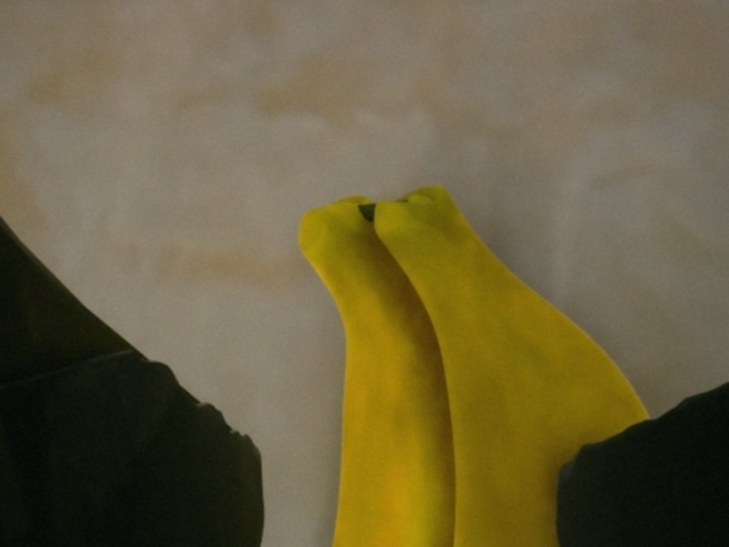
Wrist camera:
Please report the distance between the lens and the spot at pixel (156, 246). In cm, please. 20.5cm.
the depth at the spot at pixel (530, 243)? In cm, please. 17.3cm.
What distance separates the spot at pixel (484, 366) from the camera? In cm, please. 11.3cm.
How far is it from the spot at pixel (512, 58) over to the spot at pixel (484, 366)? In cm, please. 10.6cm.
